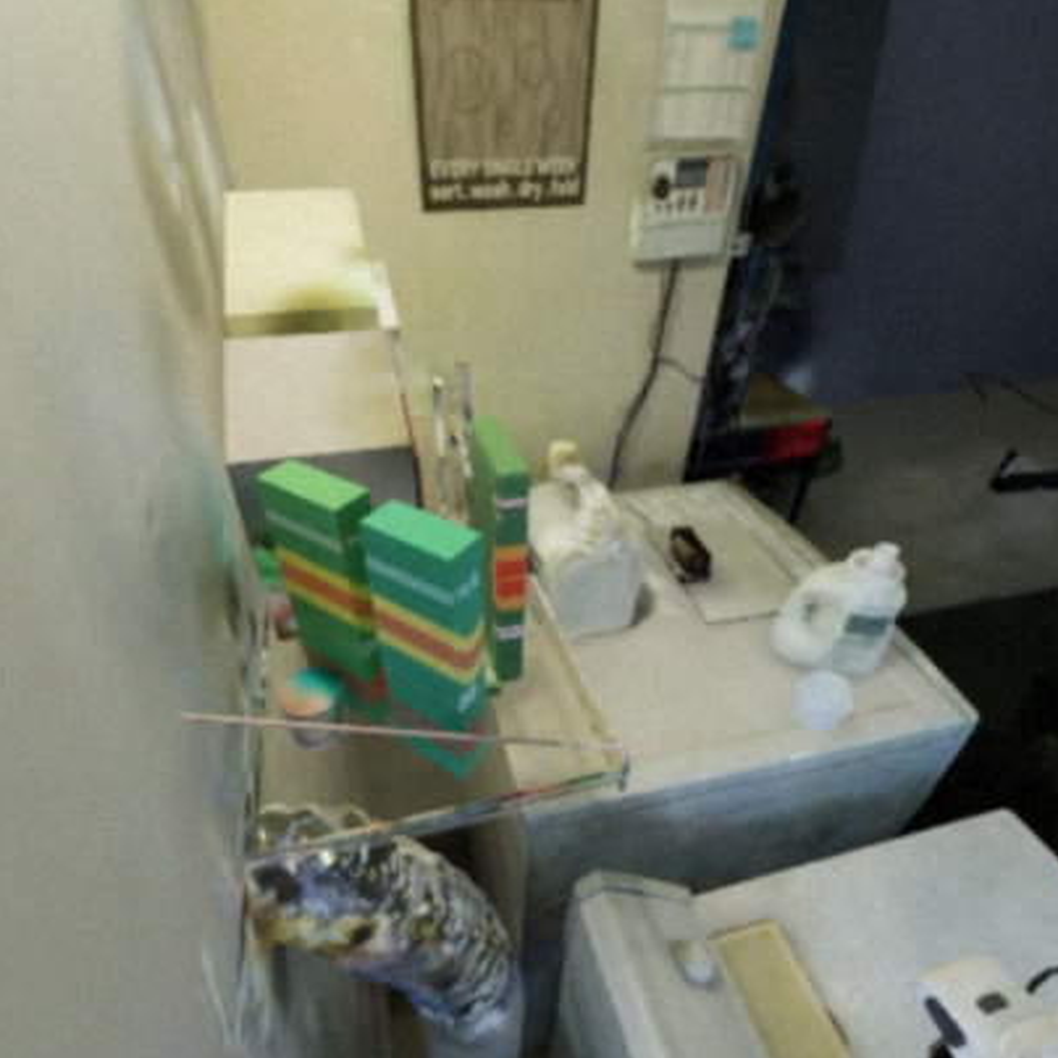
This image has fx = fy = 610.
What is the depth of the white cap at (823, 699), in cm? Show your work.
True size ≈ 8.5 cm
Endpoints: (823, 670), (823, 732)
Apparent size = 732 - 670 = 62 px
Distance = focal length * true size / apparent size = 610 * 8.5 / 62 = 83.6 cm
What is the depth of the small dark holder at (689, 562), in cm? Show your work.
True size ≈ 11.1 cm
Endpoints: (670, 533), (703, 582)
Apparent size = sqrt((703 - 670)^2 + (582 - 533)^2) = 59 px
Distance = focal length * true size / apparent size = 610 * 11.1 / 59 = 114.8 cm
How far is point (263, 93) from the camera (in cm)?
86.8
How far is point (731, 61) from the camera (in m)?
0.998
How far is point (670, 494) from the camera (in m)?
1.319
